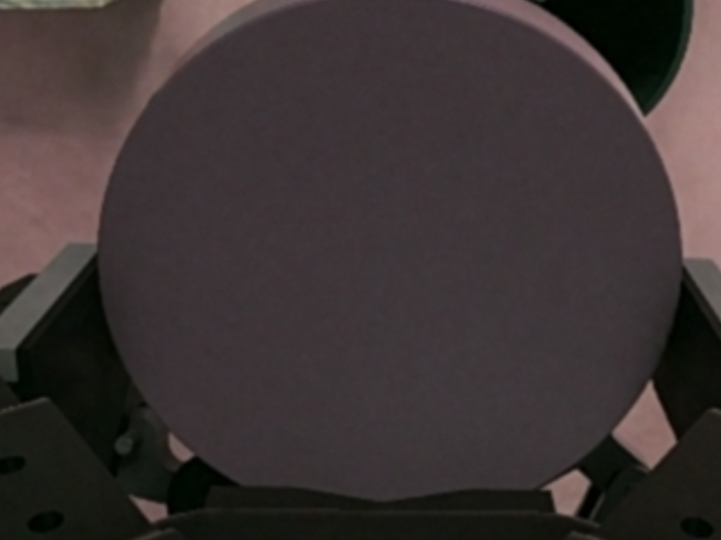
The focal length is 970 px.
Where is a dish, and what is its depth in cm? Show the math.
Position in the image: (516, 297)
Opposite edges: (97, 233), (679, 233)
Span in pixels = 679 - 97 = 582 px
Real span ~ 7.9 cm
Distance = focal length * real span / span in pixels = 970 * 7.9 / 582 = 13.2 cm
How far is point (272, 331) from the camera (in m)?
0.136
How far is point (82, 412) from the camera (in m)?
0.128
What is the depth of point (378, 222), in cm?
13.1
